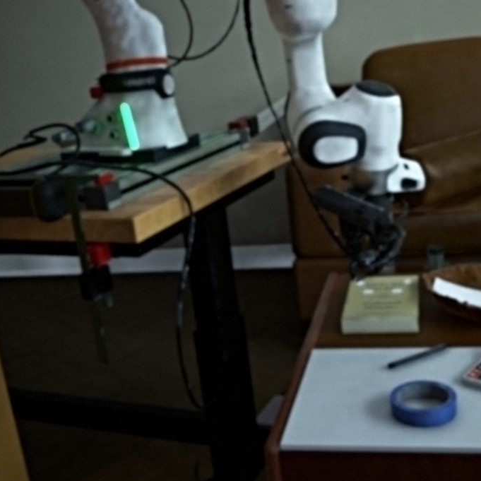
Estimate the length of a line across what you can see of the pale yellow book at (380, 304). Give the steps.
Physical size ≈ 13.5 cm
Edges: (344, 305), (418, 303)
Apparent size = √((418 − 344)² + (305 − 303)²) = 74 px
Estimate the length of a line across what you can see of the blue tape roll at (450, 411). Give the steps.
Physical size ≈ 9.1 cm
Edges: (389, 404), (456, 404)
Apparent size = 456 − 389 = 67 px
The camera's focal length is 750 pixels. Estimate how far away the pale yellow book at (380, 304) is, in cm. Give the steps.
Depth = focal length × physical size / apparent size = 750 × 13.5 / 74 = 136.8 cm
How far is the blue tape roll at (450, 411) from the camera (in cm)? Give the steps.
Depth = focal length × physical size / apparent size = 750 × 9.1 / 67 = 101.9 cm
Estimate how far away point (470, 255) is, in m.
2.10
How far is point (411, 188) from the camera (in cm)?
128.6
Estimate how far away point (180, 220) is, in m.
1.28
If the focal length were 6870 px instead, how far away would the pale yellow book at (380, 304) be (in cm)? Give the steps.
Depth = focal length × physical size / apparent size = 6870 × 13.5 / 74 = 1253.3 cm
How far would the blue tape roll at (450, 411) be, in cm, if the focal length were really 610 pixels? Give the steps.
Depth = focal length × physical size / apparent size = 610 × 9.1 / 67 = 82.9 cm
